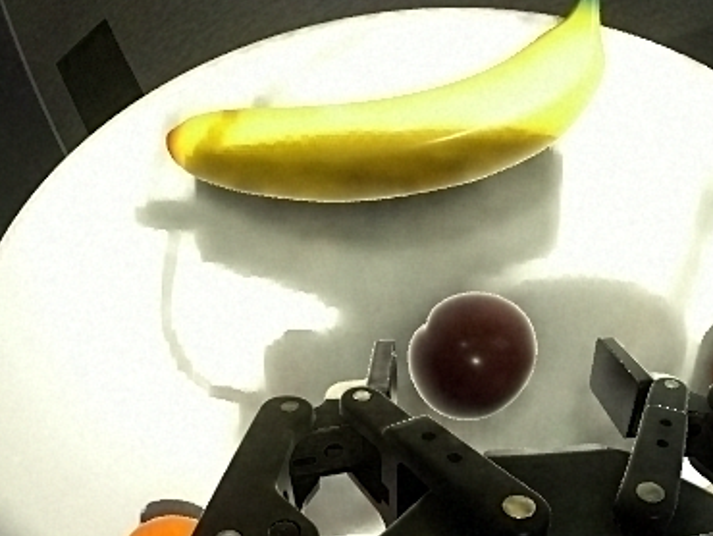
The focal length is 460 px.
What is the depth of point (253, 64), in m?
0.166
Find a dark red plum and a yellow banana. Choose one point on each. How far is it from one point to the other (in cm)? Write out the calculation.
Dark red plum: pixel (473, 380), depth ≈ 15.3 cm
Yellow banana: pixel (446, 151), depth ≈ 14.2 cm
Gap in the image plane ≈ 7.6 cm
Depth gap = 15.3 - 14.2 = 1.1 cm
Total distance = √(gap in the image plane² + depth gap²) = √(7.6² + 1.1²) = 7.7 cm
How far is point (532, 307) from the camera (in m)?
0.198
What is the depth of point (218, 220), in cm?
18.8
